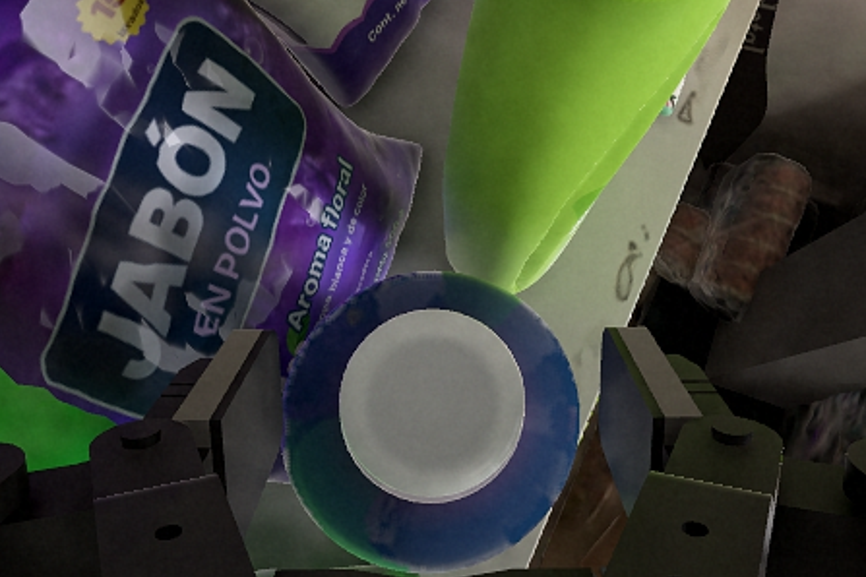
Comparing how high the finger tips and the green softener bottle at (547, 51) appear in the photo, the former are lower.
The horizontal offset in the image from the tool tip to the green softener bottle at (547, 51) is 24 millimetres right.
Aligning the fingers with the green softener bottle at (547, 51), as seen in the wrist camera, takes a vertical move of 52 millimetres up.
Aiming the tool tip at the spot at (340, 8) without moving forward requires 46 millimetres left and 60 millimetres up.
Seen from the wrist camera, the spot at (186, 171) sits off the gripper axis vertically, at 8 millimetres up.
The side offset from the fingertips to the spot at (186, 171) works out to 87 millimetres left.
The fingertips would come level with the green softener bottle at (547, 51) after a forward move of 71 millimetres.
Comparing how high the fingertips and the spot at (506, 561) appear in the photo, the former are higher.
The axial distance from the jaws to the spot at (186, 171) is 158 millimetres.
